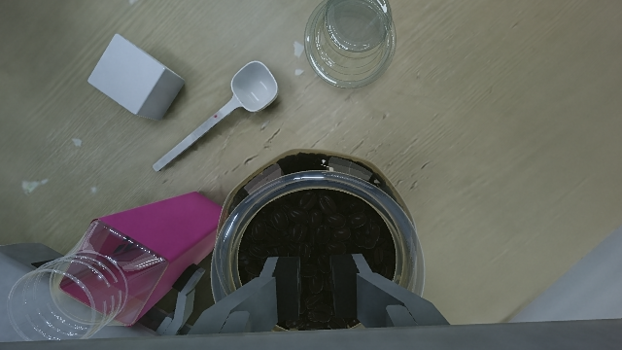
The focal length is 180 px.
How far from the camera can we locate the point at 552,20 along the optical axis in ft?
0.67

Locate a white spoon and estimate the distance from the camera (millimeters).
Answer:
(259, 93), 206 millimeters

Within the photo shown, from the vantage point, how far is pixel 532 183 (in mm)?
219

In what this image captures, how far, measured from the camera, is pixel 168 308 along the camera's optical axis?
0.750 feet

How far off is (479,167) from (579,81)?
14.7cm

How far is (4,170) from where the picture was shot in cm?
21.2

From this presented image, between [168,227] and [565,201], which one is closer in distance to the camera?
[168,227]

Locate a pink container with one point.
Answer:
(133,239)

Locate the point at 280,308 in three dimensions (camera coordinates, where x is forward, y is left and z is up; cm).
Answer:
(7.0, 1.2, -5.1)

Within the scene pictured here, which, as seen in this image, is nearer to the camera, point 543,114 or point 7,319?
point 7,319

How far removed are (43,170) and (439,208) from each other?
471 mm

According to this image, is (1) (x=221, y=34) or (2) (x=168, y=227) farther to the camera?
(1) (x=221, y=34)

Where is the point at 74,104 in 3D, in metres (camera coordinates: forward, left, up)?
(0.207, 0.269, 0.080)

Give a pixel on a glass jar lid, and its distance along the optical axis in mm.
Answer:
[344,45], 161 mm

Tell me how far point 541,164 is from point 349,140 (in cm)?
23.2

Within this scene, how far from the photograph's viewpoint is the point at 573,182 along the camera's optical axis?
0.720 feet

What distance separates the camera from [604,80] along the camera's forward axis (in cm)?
21.0

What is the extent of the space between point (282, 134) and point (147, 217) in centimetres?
14.1

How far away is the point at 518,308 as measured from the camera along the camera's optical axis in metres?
0.23

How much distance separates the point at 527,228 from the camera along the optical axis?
224mm
